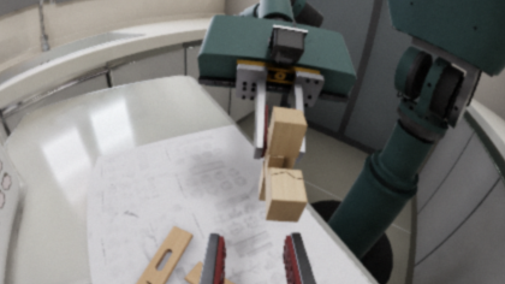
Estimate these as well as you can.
(1) Advance the TCP 2.1 cm along its approach direction: would it remain short of the flat slotted wood board near (x=156, y=280)? Reply YES or NO.
Solution: YES
(2) Relative to the gripper, how far over to the left or right is the flat slotted wood board near (x=156, y=280)? Answer in a sentence.
Solution: To line the gripper up with the flat slotted wood board near (x=156, y=280), it needs to move 9.8 cm left.
(3) how far left or right do the fingers have to go to be in line with the point at (x=94, y=193)
Answer in a sentence.
Solution: The side offset from the fingertips to the point at (x=94, y=193) works out to 23.4 cm left.
(4) gripper to the point at (x=114, y=283) move?? left right up down fwd back
Answer in a sentence.
Solution: The displacement from the fingertips to the point at (x=114, y=283) in the end-effector frame is 15.0 cm left, 11.9 cm down and 3.0 cm forward.
